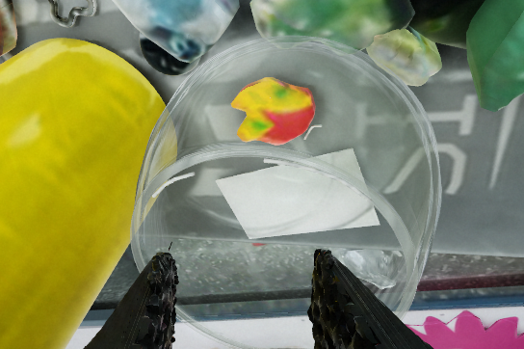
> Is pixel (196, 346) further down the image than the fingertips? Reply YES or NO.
YES
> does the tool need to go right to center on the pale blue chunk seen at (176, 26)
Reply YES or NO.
NO
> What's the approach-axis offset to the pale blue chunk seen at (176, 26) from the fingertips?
0.052 m
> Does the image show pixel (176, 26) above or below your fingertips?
above
